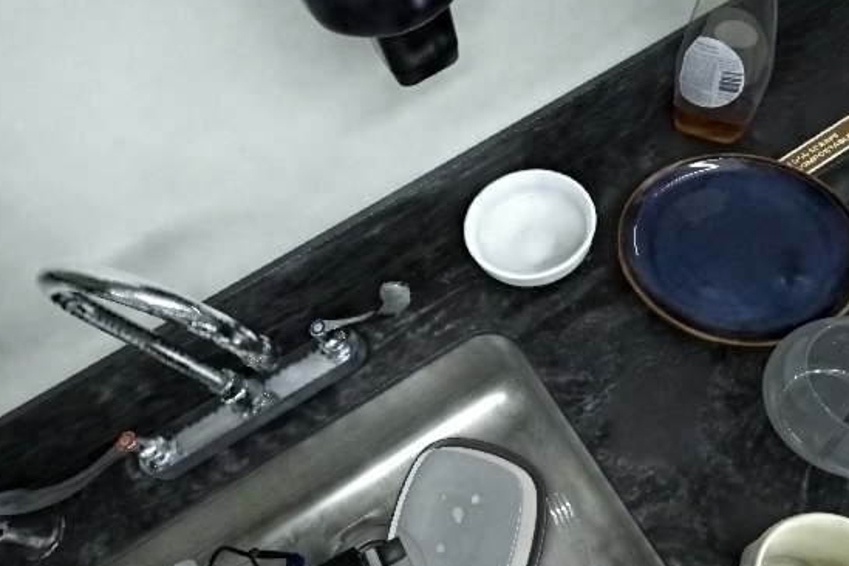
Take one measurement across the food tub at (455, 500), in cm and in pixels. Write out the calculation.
Physical span ~ 16.2 cm
Edge pixels: (394, 508), (540, 557)
Span in the image = sqrt((540 - 394)**2 + (557 - 508)**2) = 154 px
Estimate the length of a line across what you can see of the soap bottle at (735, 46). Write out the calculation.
Physical span ~ 8.8 cm
Edge pixels: (686, 31), (773, 59)
Span in the image = sqrt((773 - 686)**2 + (59 - 31)**2) = 91 px
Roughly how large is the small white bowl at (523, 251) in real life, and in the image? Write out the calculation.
Physical span ~ 13.5 cm
Edge pixels: (464, 228), (594, 228)
Span in the image = 594 - 464 = 130 px
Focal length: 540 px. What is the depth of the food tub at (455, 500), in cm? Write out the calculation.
Distance from the camera = focal length * physical span / span in the image = 540 * 16.2 / 154 = 56.8 cm
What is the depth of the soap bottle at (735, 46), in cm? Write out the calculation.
Distance from the camera = focal length * physical span / span in the image = 540 * 8.8 / 91 = 52.2 cm
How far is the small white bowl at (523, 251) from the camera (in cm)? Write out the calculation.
Distance from the camera = focal length * physical span / span in the image = 540 * 13.5 / 130 = 56.1 cm
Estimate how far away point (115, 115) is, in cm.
36.5
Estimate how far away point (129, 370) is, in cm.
52.1
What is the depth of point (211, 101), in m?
0.390
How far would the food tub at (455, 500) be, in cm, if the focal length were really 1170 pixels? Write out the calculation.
Distance from the camera = focal length * physical span / span in the image = 1170 * 16.2 / 154 = 123.1 cm
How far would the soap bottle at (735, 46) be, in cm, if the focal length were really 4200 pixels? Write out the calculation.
Distance from the camera = focal length * physical span / span in the image = 4200 * 8.8 / 91 = 406.2 cm
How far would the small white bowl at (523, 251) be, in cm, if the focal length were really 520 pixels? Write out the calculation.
Distance from the camera = focal length * physical span / span in the image = 520 * 13.5 / 130 = 54.0 cm
